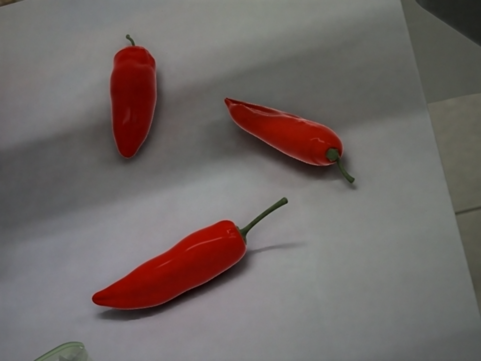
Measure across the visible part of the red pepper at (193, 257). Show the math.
Physical size ≈ 4.0 cm
Edges: (182, 238), (208, 280)
Apparent size = √((208 − 182)² + (280 − 238)²) = 49 px
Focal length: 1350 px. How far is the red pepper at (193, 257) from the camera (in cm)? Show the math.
Distance from the camera = focal length × physical size ÷ apparent size = 1350 × 4.0 ÷ 49 = 110.2 cm
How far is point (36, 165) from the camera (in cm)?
124.3
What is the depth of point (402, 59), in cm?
120.6
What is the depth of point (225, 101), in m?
1.193
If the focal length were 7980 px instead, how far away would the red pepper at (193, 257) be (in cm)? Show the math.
Distance from the camera = focal length × physical size ÷ apparent size = 7980 × 4.0 ÷ 49 = 651.4 cm
